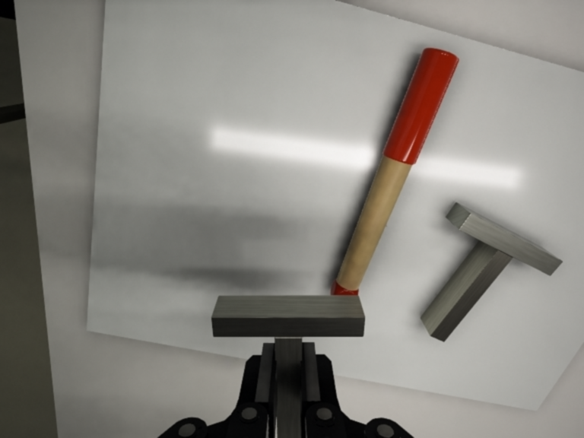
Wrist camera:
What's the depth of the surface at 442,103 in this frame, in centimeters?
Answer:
About 17.6 centimeters from the camera.
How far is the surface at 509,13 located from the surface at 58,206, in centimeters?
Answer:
My estimate is 24.2 centimeters.
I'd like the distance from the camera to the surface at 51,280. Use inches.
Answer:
Approximately 8.4 inches.
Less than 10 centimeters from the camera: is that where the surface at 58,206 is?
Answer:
nope
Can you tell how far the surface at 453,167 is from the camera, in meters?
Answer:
0.187 meters from the camera.
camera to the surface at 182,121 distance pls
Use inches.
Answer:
Its depth is about 6.9 inches.
